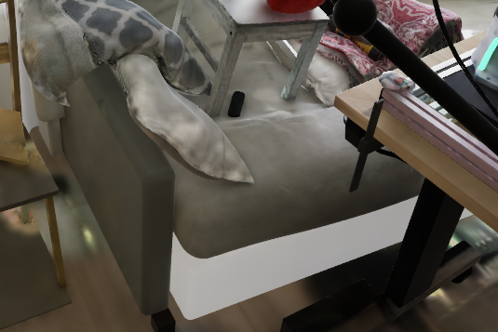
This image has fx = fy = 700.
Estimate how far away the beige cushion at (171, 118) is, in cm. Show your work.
True span ≈ 36.9 cm
Opposite edges: (116, 64), (236, 182)
Span in the image = √((236 - 116)² + (182 - 64)²) = 168 px
Distance = focal length · true span / span in the image = 700 · 36.9 / 168 = 153.8 cm
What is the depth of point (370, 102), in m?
1.313
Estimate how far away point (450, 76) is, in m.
1.312
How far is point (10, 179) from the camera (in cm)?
171.0
